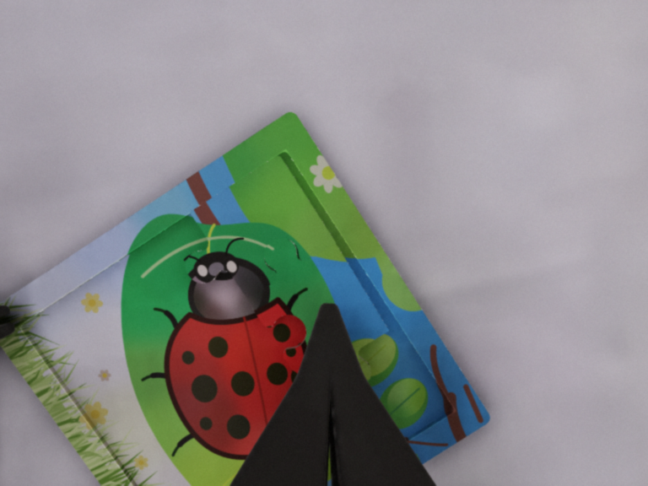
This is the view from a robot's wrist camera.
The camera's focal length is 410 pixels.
Prompt: depth of the ladybug puzzle board at x=197, y=349
Report lengths in inches. Leave out the unit.
Response: 6.5

Prompt: Next, the distance between the point at x=360, y=358 and the ladybug puzzle board at x=197, y=349. Report lengths in inches. Leave out the unit.
Response: 2.6

Prompt: farther from camera: the point at x=295, y=416 or the point at x=107, y=425?
Response: point at x=107, y=425

